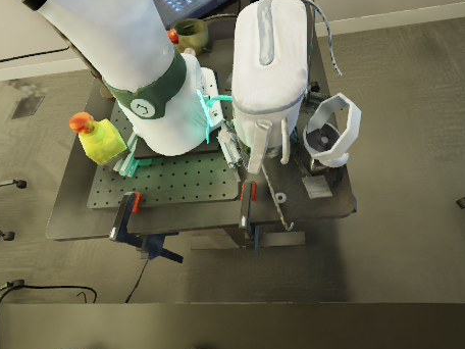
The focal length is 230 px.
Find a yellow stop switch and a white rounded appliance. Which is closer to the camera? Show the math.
Yellow stop switch: at (106, 140), depth ≈ 41.4 cm
White rounded appliance: at (265, 66), depth ≈ 24.1 cm
Depths: 24.1 < 41.4
Closer: white rounded appliance
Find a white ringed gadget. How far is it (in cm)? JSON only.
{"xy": [329, 155], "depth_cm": 31.2}
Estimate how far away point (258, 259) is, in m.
1.26
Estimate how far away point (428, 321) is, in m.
0.46
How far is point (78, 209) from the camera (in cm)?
46.9
